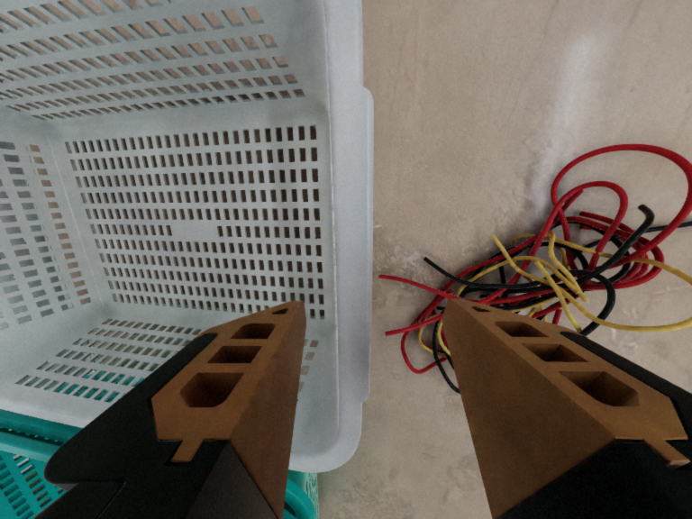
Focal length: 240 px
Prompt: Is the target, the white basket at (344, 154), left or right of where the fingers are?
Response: Left.

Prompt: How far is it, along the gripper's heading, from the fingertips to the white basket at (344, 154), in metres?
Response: Approximately 0.027 metres.

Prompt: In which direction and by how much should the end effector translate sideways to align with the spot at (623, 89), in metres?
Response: 0.164 metres to the right.

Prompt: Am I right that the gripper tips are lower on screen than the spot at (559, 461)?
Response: No.

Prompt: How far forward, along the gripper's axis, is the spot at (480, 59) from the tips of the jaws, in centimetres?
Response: Approximately 13.6 centimetres.

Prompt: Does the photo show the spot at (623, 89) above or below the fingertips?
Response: Above.

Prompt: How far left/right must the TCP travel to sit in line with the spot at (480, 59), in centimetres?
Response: 7.8 centimetres to the right.

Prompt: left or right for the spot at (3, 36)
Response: Left.

